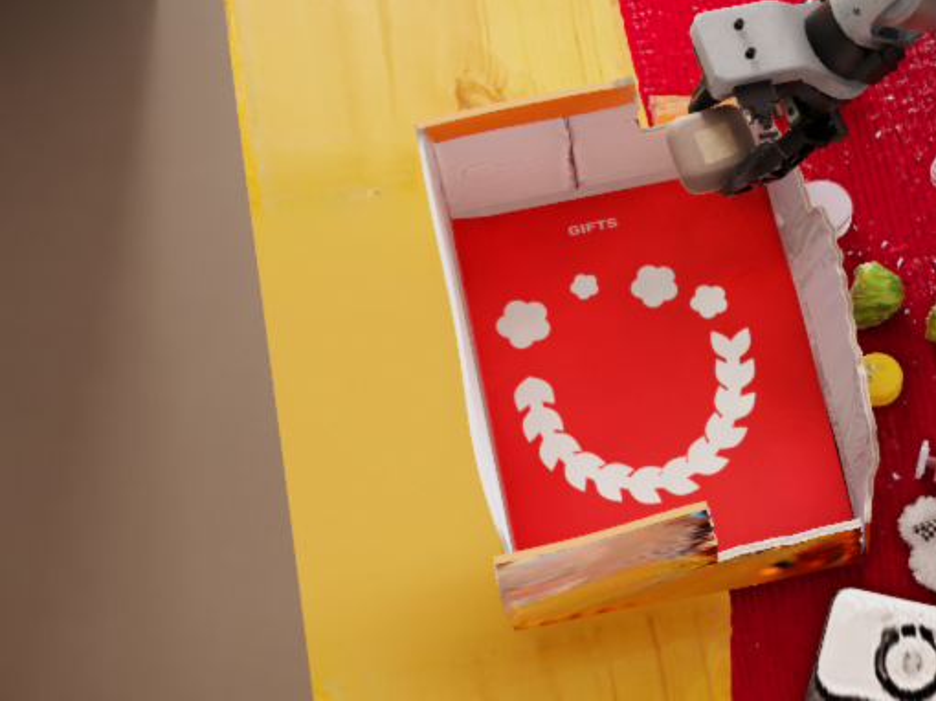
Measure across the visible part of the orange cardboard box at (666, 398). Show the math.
True size ≈ 31.5 cm
Edge pixels: (607, 82), (703, 594)
Size in pixels = √((703 − 607)² + (594 − 82)²) = 521 px
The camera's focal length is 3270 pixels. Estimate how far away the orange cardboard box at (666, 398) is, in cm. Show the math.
Distance from the camera = focal length × true size / size in pixels = 3270 × 31.5 / 521 = 197.7 cm
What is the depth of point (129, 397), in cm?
284.7
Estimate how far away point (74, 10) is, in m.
3.017
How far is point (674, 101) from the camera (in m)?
2.102
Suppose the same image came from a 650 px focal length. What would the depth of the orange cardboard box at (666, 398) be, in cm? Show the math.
Distance from the camera = focal length × true size / size in pixels = 650 × 31.5 / 521 = 39.3 cm
